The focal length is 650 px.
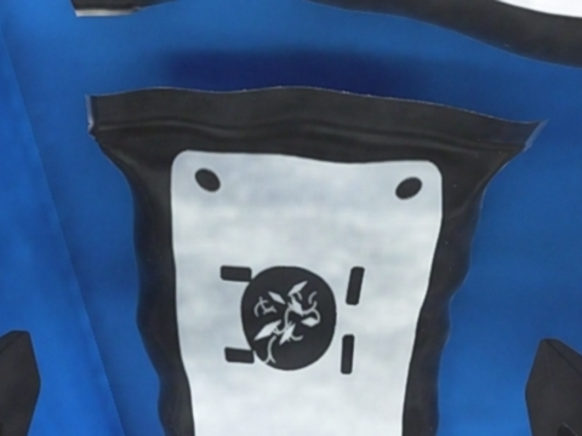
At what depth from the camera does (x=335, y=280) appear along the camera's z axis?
0.14 m

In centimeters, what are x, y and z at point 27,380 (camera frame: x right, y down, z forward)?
(-4.6, 2.8, 11.4)

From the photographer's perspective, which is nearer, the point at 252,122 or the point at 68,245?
the point at 252,122

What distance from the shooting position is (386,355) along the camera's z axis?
0.15 m

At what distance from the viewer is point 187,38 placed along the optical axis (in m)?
0.14

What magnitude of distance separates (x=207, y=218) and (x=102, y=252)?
0.05 meters

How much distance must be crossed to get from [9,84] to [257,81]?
2.12 inches

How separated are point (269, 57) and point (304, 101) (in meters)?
0.02

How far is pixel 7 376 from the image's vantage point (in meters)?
0.11

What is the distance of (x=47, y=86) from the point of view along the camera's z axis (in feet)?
0.47

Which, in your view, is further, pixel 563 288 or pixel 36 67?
pixel 563 288

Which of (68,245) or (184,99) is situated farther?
(68,245)

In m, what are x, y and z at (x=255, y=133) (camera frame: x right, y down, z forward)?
(-0.007, -0.016, 0.126)

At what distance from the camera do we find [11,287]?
0.15 metres

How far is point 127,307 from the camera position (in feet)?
0.58

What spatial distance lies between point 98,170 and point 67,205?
14 mm

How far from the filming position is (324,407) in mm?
157
